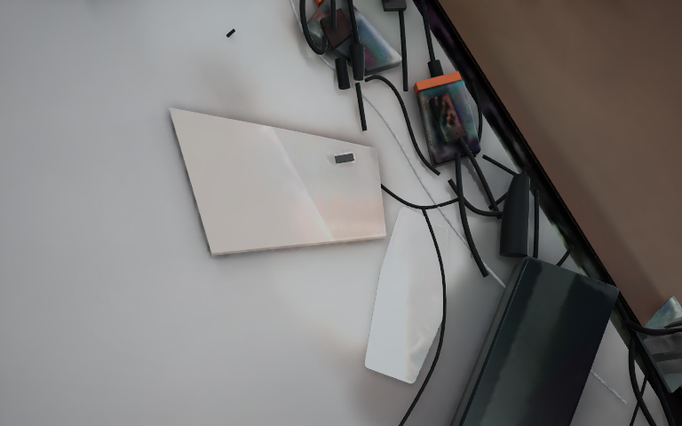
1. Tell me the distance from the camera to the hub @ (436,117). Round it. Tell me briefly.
99 centimetres.
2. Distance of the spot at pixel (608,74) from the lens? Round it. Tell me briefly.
Around 103 centimetres.
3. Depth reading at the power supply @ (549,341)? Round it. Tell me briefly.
About 94 centimetres.
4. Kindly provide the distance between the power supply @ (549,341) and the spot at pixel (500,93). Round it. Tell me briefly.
Somewhere around 25 centimetres.
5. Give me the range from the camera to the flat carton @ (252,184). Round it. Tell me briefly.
Roughly 97 centimetres.
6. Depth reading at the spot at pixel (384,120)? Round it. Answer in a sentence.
The depth is 101 centimetres.
